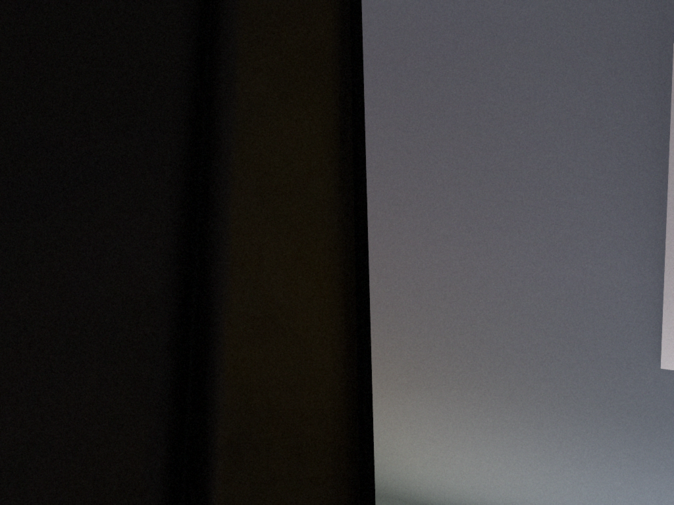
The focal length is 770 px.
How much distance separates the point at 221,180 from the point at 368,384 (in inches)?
1.09

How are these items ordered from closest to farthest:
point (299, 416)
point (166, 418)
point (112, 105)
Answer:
point (299, 416)
point (166, 418)
point (112, 105)

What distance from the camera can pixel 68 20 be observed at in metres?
0.162

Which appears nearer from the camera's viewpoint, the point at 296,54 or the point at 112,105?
the point at 296,54

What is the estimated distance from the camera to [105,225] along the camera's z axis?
14.5 cm

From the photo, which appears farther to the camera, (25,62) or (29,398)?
(25,62)

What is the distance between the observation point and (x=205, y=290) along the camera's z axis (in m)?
0.079

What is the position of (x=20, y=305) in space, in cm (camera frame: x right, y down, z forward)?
(-5.8, 1.0, 14.0)

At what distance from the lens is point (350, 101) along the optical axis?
0.291ft

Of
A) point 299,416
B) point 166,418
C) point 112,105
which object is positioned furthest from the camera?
point 112,105

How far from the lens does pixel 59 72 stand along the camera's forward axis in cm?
15.7

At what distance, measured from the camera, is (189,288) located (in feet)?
0.448

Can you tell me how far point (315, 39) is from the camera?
0.091 meters

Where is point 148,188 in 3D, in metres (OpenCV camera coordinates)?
(-0.036, -0.012, 0.148)

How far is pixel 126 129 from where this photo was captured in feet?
0.499

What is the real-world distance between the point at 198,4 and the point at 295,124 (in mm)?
86

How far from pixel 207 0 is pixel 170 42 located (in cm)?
1.1

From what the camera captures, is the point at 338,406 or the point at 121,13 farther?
the point at 121,13

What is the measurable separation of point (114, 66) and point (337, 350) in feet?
0.339

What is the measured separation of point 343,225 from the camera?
0.273 ft

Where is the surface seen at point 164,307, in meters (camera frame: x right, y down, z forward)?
(-0.031, 0.010, 0.139)

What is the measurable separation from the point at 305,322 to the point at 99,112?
9.4 cm
